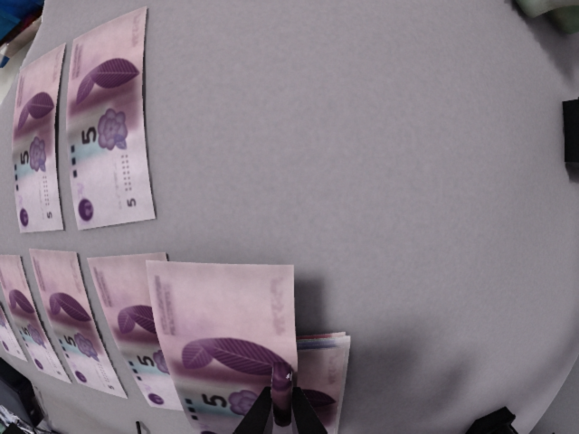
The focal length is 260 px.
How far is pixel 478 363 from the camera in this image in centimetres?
16.2

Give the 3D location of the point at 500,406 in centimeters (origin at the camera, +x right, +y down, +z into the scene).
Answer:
(27.5, 24.7, 18.6)

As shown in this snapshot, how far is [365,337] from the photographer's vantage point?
147 mm

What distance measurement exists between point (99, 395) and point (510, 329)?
0.390 meters

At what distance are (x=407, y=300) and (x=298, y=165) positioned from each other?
0.348ft

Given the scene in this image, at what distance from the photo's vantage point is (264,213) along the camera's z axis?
0.131 m

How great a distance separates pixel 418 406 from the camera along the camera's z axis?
16.6 centimetres

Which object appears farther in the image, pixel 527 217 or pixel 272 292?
pixel 527 217

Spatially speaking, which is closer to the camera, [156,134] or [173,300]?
[173,300]

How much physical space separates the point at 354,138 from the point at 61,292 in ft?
0.741

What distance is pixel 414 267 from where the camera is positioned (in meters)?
0.140

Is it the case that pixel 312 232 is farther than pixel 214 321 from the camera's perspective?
Yes

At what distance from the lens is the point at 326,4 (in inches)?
4.41

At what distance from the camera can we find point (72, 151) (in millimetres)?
117

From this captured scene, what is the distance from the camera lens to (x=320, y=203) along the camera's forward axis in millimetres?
132

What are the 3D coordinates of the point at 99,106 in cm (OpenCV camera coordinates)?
(-11.4, -6.6, 11.3)

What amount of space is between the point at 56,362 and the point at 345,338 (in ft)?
0.871
